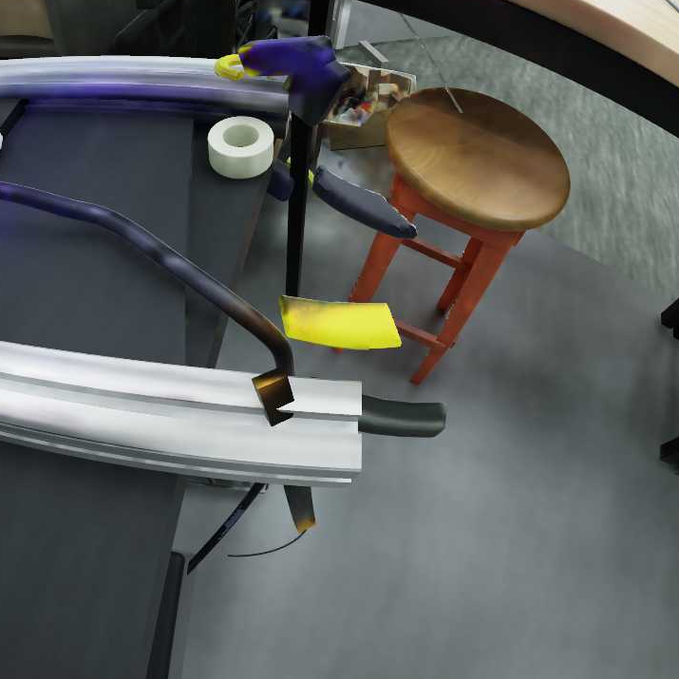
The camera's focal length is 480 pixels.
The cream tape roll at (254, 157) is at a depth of 28.0 centimeters.
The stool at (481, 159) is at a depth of 69.5 centimeters.
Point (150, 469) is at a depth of 20.4 centimeters.
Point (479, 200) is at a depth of 65.1 centimeters.
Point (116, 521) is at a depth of 19.0 centimeters.
